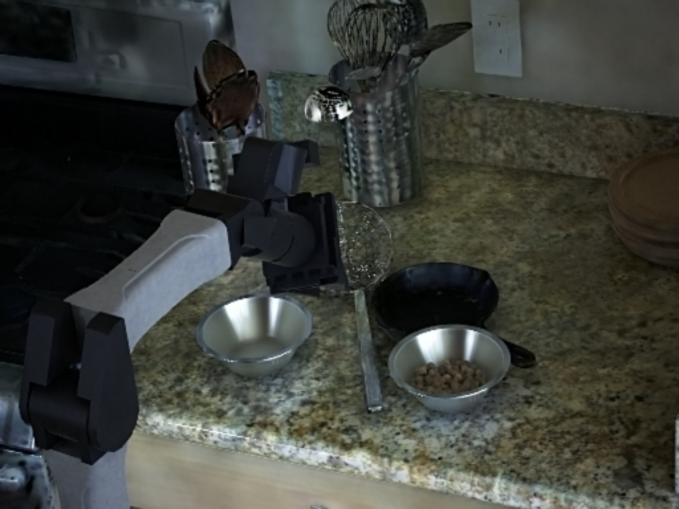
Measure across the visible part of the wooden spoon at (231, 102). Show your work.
Real span ≈ 8.7 cm
Edge pixels: (220, 131), (244, 70)
Span in the image = sqrt((244 - 220)^2 + (131 - 70)^2) = 66 px
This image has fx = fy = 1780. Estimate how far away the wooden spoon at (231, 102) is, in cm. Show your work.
Distance = focal length * real span / span in the image = 1780 * 8.7 / 66 = 234.6 cm
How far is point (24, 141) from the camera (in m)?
2.638
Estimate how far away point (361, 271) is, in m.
2.276
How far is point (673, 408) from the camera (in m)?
2.011
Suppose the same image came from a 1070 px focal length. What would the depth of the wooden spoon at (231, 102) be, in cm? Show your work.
Distance = focal length * real span / span in the image = 1070 * 8.7 / 66 = 141.0 cm
